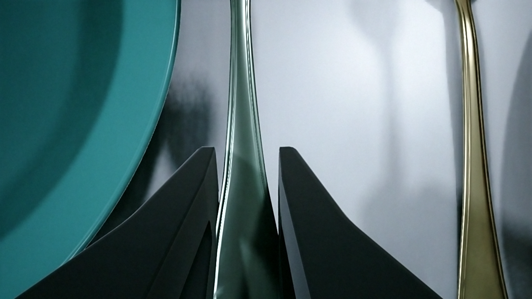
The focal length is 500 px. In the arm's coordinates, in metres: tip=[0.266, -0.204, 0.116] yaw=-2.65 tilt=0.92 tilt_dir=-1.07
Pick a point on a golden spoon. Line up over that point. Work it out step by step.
Golden spoon: pixel (481, 283)
Spot straight below the gripper: (259, 214)
Error right in the image ≈ 0.071 m
Error up in the image ≈ -0.023 m
Image right, in the arm's axes = (cos(yaw), sin(yaw)) = (cos(-2.65), sin(-2.65)) = (-0.882, -0.472)
Image up, in the arm's axes = (-sin(yaw), cos(yaw)) = (0.472, -0.882)
Move = error right × image right + error up × image up = 0.071 × (-0.882, -0.472) + (-0.023) × (0.472, -0.882) = (-0.073, -0.013) m
New position = tip + move = (0.266, -0.204) + (-0.073, -0.013) = (0.193, -0.217) m
Distance to move = √((-0.073)² + (-0.013)²) = 0.074 m
Lined up before moving (within 0.02 m)? 0.074 ≥ 0.02, so no
